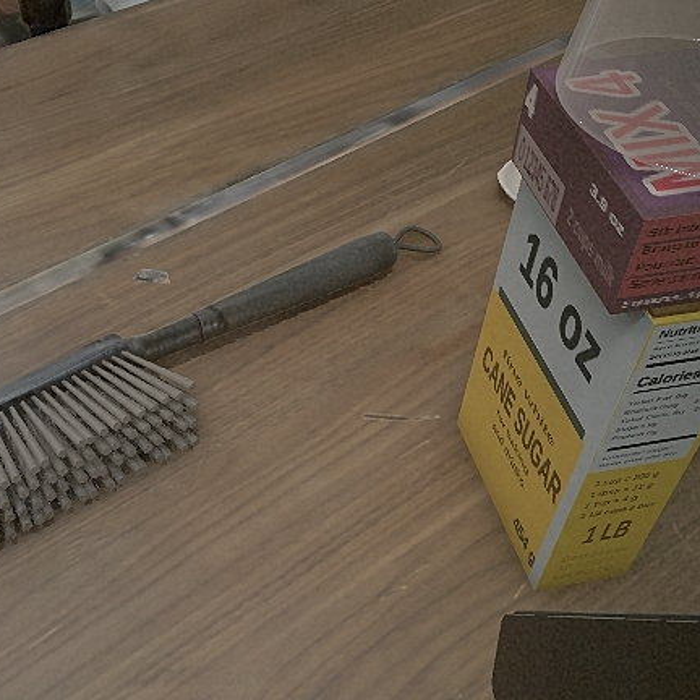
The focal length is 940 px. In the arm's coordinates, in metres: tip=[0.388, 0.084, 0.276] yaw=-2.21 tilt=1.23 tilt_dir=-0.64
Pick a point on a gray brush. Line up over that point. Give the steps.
Gray brush: at (94, 399)
Where the gripper would land: below the image
Gap right in the image ≈ -0.065 m
Gap up in the image ≈ 0.251 m
Image right, in the arm's axes = (cos(yaw), sin(yaw)) = (cos(-2.21), sin(-2.21)) = (-0.597, -0.803)
Image up, in the arm's axes = (-sin(yaw), cos(yaw)) = (0.803, -0.597)
Move = gap right · image right + gap up · image up = -0.065 · (-0.597, -0.803) + 0.251 · (0.803, -0.597) = (0.240, -0.098) m
Goal = tip + move = (0.388, 0.084) + (0.240, -0.098) = (0.628, -0.014) m
Distance to move = √(0.240² + (-0.098)²) = 0.259 m
Lined up already (within 0.02 m)? 0.259 ≥ 0.02, so no
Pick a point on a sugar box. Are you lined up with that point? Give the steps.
Sugar box: at (548, 397)
Where the gripper would land: below the image
Gap right in the image ≈ 0.128 m
Gap up in the image ≈ 0.190 m
Image right, in the arm's axes = (cos(yaw), sin(yaw)) = (cos(-2.21), sin(-2.21)) = (-0.597, -0.803)
Image up, in the arm's axes = (-sin(yaw), cos(yaw)) = (0.803, -0.597)
Move = gap right · image right + gap up · image up = 0.128 · (-0.597, -0.803) + 0.190 · (0.803, -0.597) = (0.076, -0.216) m
Goal = tip + move = (0.388, 0.084) + (0.076, -0.216) = (0.464, -0.132) m
Distance to move = √(0.076² + (-0.216)²) = 0.229 m
Lined up (within 0.02 m)? 0.229 ≥ 0.02, so no
